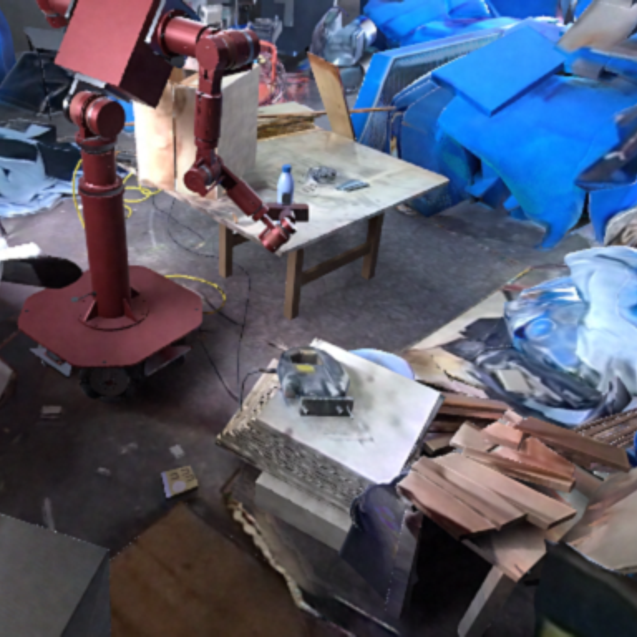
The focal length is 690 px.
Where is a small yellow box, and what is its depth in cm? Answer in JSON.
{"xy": [179, 476], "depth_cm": 212.3}
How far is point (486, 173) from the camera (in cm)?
381.5
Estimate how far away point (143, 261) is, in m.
3.187
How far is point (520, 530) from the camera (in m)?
1.635
